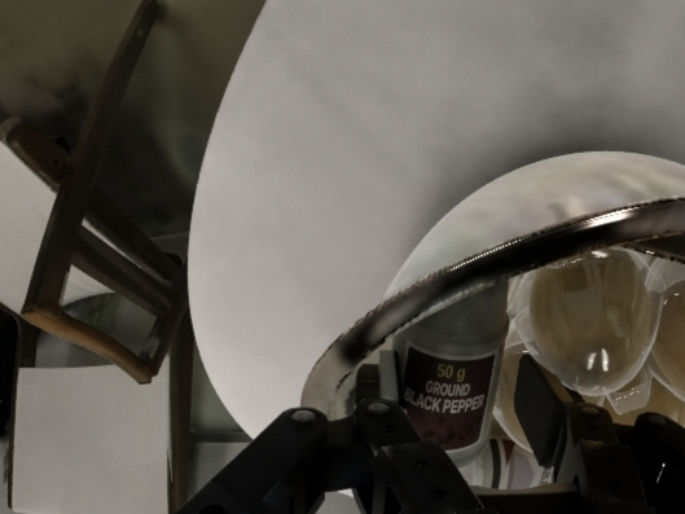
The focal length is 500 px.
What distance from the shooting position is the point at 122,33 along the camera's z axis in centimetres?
85.2

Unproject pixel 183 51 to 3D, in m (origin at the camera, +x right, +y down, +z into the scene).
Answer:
(-0.308, -0.403, 0.891)

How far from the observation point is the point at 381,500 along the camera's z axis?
0.10 m

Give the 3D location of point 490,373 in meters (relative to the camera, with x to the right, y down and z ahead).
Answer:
(0.046, 0.036, 0.149)

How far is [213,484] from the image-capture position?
8.7 cm

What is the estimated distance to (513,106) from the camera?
149 mm

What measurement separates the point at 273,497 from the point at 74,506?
0.96m

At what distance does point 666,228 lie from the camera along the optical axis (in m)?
0.08

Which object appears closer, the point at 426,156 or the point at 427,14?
the point at 427,14

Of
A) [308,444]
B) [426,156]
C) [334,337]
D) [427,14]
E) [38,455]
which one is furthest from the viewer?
[38,455]

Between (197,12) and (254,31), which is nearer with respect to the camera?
(254,31)

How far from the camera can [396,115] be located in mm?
155

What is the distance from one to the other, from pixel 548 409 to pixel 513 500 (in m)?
0.05

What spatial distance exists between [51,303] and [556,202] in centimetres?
53.2

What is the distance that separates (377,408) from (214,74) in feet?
3.10

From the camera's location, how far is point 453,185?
0.576ft

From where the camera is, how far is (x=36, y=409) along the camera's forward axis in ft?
2.84

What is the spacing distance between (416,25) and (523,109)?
4.5 centimetres

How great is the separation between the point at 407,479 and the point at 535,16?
124mm

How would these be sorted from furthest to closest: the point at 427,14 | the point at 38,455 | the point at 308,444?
1. the point at 38,455
2. the point at 427,14
3. the point at 308,444

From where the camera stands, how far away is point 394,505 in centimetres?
9.3

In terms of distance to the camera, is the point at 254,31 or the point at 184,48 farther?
the point at 184,48

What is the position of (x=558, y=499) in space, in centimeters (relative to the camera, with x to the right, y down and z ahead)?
(4.3, 4.8, 8.6)
